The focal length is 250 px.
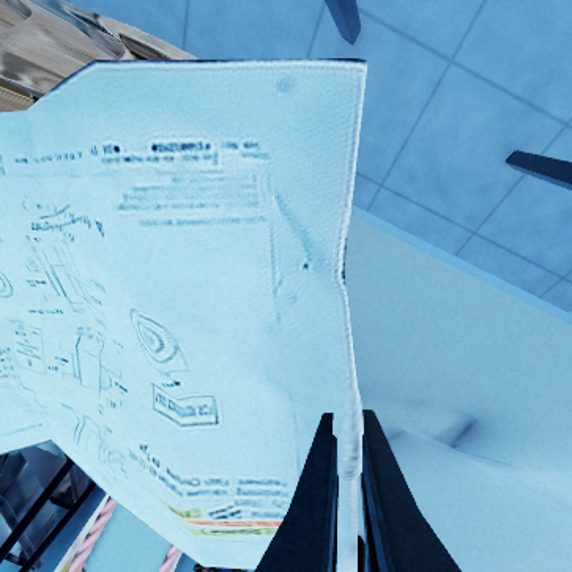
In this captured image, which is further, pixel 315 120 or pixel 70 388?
pixel 70 388

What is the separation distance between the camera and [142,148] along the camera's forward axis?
70 millimetres

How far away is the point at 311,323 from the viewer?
77 millimetres

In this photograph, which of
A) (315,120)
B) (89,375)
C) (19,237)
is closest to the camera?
(315,120)

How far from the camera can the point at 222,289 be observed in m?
0.079

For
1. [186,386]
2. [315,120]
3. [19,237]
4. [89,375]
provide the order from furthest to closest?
[89,375] → [19,237] → [186,386] → [315,120]

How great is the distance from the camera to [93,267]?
0.108m

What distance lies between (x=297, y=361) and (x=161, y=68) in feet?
0.291

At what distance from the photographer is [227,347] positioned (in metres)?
0.094

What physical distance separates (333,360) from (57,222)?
0.129m

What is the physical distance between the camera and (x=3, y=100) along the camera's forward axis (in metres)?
0.182

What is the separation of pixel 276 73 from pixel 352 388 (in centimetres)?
8.8

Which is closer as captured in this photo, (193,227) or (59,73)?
(193,227)

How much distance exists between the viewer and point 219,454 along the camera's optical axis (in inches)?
4.79

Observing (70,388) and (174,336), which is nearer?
(174,336)

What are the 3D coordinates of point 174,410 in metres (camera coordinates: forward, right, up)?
(0.123, -0.042, -0.049)

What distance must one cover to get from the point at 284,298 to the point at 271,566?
0.163 ft

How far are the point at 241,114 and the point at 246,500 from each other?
14.9 cm

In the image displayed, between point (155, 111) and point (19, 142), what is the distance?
97 millimetres

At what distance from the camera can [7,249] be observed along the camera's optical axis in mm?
149

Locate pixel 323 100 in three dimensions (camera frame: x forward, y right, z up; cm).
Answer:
(5.4, 1.0, 4.6)

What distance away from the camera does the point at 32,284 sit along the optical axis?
0.158m

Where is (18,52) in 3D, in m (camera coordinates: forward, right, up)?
(0.136, -0.128, 0.119)
